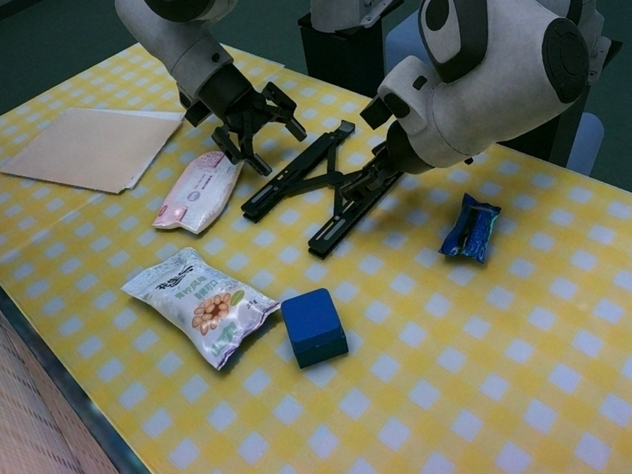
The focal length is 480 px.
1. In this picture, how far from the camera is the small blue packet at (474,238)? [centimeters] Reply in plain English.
The small blue packet at (474,238) lies at roughly 63 centimetres from the camera.
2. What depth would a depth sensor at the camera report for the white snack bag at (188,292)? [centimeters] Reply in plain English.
Relative to the camera, the white snack bag at (188,292) sits at a depth of 63 centimetres.
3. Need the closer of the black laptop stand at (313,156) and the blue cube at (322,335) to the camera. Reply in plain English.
Between the black laptop stand at (313,156) and the blue cube at (322,335), the one closer to the camera is the blue cube.
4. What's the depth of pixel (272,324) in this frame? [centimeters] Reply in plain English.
Pixel (272,324) has a depth from the camera of 63 centimetres.
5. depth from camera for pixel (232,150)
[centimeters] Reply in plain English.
Relative to the camera, pixel (232,150) sits at a depth of 73 centimetres.
